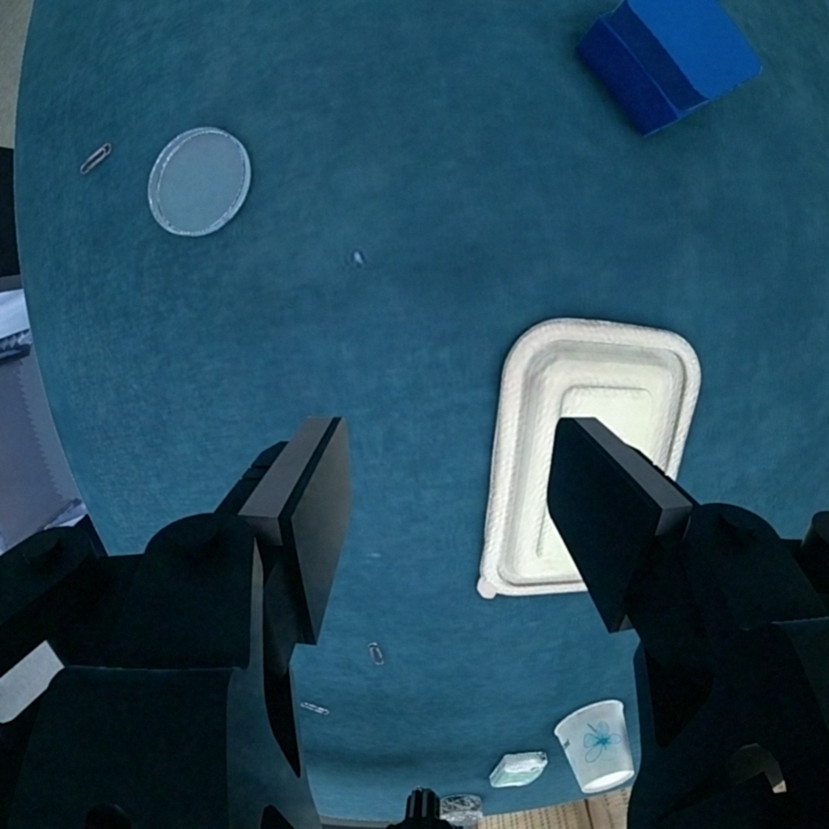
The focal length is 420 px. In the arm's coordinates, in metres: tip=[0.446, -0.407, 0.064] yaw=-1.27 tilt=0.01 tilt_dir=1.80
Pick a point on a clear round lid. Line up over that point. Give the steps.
Clear round lid: pixel (197, 161)
Where the gripper would land: (432, 344)
Offset right in the picture ≈ -0.127 m
Offset up in the picture ≈ 0.106 m
Picture right, in the arm's axes = (cos(yaw), sin(yaw)) = (cos(-1.27), sin(-1.27)) = (0.296, -0.955)
Picture up, in the arm's axes = (-sin(yaw), cos(yaw)) = (0.955, 0.296)
Move = offset right * picture right + offset up * picture up = -0.127 * (0.296, -0.955) + 0.106 * (0.955, 0.296) = (0.064, 0.153) m
New position = tip + move = (0.446, -0.407) + (0.064, 0.153) = (0.510, -0.254) m
Distance to move = sqrt(0.064^2 + 0.153^2) = 0.166 m
Lined up to begin with (within 0.02 m)? 0.166 >= 0.02, so no
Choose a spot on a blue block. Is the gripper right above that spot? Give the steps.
Blue block: pixel (649, 66)
Where the gripper would land: (432, 344)
Offset right in the picture ≈ 0.099 m
Offset up in the picture ≈ 0.146 m
Picture right, in the arm's axes = (cos(yaw), sin(yaw)) = (cos(-1.27), sin(-1.27)) = (0.296, -0.955)
Picture up, in the arm's axes = (-sin(yaw), cos(yaw)) = (0.955, 0.296)
Move = offset right * picture right + offset up * picture up = 0.099 * (0.296, -0.955) + 0.146 * (0.955, 0.296) = (0.169, -0.051) m
New position = tip + move = (0.446, -0.407) + (0.169, -0.051) = (0.615, -0.458) m
Distance to move = sqrt(0.169^2 + (-0.051)^2) = 0.177 m
Lined up (within 0.02 m)? 0.177 >= 0.02, so no
